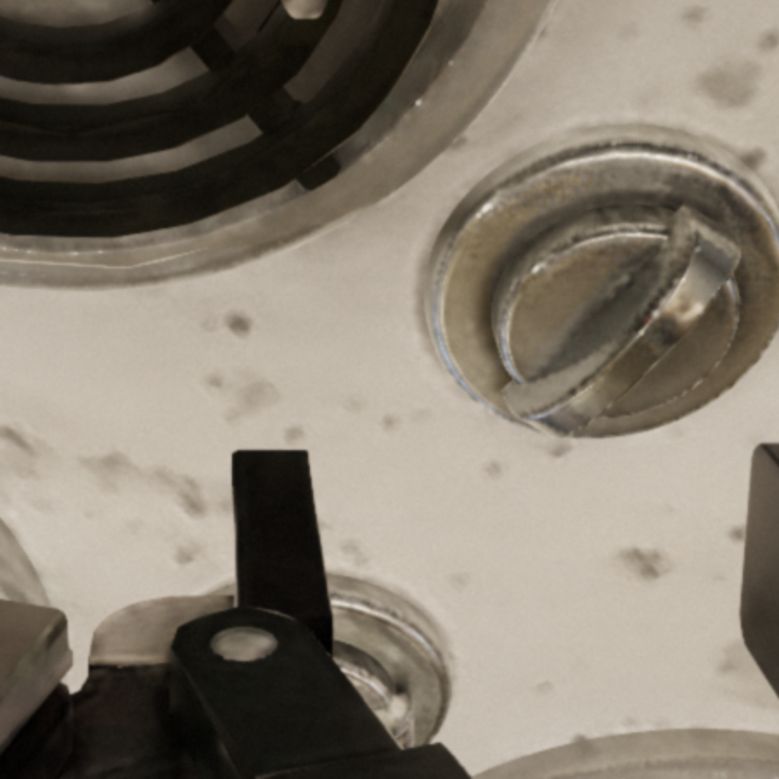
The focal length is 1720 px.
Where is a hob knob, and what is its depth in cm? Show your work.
Position in the image: (639, 269)
Edge pixels: (498, 347), (733, 274)
Size in pixels = sqrt((733 - 498)**2 + (347 - 274)**2) = 246 px
Physical size ~ 3.4 cm
Depth = focal length * physical size / size in pixels = 1720 * 3.4 / 246 = 23.8 cm
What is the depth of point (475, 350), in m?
0.254
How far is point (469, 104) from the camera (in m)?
0.224
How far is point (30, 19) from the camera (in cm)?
22.2
